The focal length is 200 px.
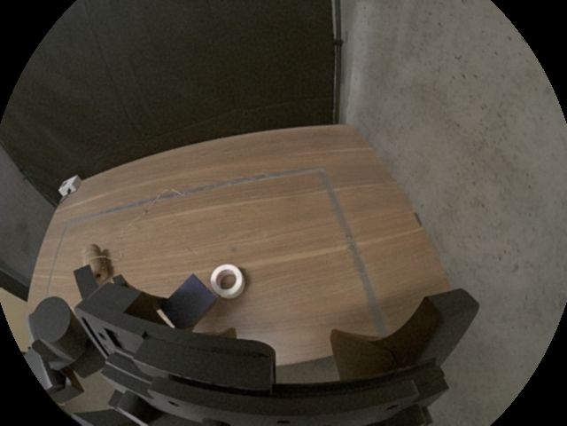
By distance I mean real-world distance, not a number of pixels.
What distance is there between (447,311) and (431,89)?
522 mm

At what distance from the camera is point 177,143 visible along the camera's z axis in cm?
69.7

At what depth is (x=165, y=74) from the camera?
0.479 meters

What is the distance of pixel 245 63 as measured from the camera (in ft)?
1.753

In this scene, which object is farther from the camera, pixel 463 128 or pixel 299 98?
pixel 299 98

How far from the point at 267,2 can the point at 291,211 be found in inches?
25.46

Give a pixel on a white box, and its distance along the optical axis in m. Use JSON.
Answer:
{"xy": [64, 191], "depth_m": 0.590}

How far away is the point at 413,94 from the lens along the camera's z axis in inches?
15.51

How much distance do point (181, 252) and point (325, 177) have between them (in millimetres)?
439

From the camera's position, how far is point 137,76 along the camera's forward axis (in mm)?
438

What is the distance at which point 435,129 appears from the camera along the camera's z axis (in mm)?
359

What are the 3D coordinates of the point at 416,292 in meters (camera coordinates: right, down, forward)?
(0.300, 0.179, 0.369)

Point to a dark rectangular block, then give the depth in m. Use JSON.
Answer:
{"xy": [188, 299], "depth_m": 0.299}

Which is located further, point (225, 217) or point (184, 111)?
point (184, 111)

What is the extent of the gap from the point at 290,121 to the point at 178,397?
32.67 inches

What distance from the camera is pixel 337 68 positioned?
1.971 feet

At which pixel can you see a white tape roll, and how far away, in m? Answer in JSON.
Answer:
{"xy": [224, 269], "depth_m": 0.396}

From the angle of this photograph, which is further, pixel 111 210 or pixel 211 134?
pixel 211 134

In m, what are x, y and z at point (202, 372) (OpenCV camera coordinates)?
(-0.015, 0.030, 0.028)

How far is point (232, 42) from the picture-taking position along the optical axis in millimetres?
467
